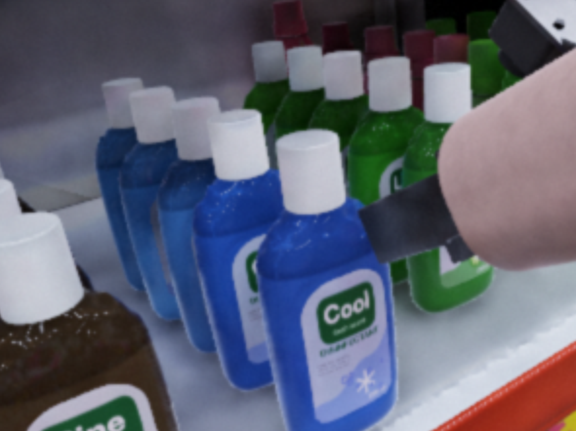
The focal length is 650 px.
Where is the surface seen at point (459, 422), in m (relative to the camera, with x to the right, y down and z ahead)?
(0.093, 0.112, 0.343)

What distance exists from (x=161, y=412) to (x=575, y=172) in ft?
0.700

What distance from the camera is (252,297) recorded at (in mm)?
391

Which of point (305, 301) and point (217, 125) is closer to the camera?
point (305, 301)

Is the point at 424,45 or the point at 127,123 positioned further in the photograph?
the point at 424,45

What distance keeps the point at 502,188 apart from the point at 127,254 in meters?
0.439

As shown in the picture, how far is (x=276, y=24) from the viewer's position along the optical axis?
82.8 centimetres

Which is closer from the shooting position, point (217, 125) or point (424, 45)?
point (217, 125)

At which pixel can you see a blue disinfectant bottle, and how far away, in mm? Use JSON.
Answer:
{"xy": [309, 322], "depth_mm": 322}

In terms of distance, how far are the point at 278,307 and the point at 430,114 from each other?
184mm

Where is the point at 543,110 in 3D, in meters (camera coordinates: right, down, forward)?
(0.057, -0.024, 0.143)

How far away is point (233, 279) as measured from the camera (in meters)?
0.383

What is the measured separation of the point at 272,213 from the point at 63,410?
0.163 m

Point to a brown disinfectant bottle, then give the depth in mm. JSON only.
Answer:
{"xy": [53, 420], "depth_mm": 260}

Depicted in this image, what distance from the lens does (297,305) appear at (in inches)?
12.51

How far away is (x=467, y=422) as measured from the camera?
345mm

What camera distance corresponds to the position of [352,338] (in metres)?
0.336

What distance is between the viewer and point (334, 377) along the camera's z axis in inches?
13.32

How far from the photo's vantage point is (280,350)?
330mm
